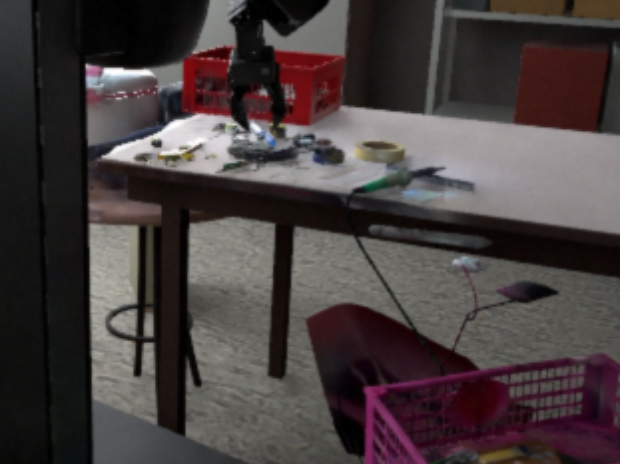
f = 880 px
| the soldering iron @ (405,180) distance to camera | 5.1 feet |
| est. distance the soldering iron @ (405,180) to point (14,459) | 2.6 feet |
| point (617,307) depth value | 10.5 feet |
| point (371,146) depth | 5.8 feet |
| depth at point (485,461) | 4.2 feet |
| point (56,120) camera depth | 3.6 feet |
